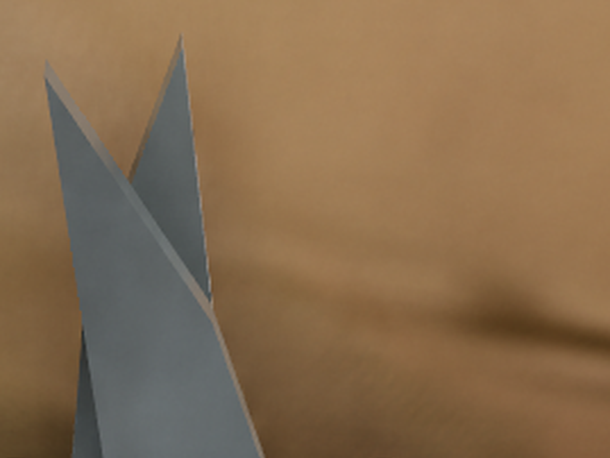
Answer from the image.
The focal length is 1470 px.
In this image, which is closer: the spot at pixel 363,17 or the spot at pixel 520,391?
the spot at pixel 363,17
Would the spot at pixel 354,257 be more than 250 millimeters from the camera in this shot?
no
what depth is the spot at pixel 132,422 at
128 millimeters
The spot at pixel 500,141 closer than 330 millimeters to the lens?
yes
